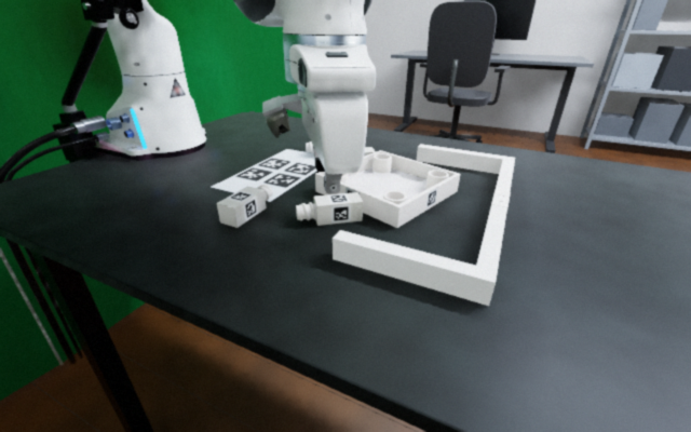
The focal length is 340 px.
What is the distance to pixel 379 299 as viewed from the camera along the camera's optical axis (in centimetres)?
33.9

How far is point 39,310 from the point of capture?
1017 millimetres

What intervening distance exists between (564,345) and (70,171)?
0.78 metres

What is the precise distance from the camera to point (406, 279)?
360 millimetres

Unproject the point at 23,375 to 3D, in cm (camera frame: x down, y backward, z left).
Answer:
(47.5, -103.0, 96.2)

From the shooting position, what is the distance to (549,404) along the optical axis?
0.25 meters

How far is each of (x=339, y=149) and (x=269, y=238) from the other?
0.551 ft

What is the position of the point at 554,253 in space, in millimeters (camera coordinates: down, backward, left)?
(44, -410, -249)

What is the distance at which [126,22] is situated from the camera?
52.5cm

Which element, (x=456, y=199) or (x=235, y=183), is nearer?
(x=456, y=199)

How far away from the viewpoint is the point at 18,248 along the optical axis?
2.103 ft

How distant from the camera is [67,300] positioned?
617 millimetres

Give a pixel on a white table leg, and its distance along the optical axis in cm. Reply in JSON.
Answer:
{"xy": [351, 202], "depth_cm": 45.6}

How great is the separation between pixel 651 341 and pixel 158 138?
2.540 feet

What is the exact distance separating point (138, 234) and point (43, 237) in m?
0.12

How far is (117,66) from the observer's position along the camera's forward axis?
3.547 feet

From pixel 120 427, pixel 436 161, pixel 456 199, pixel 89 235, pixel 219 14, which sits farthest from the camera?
pixel 219 14
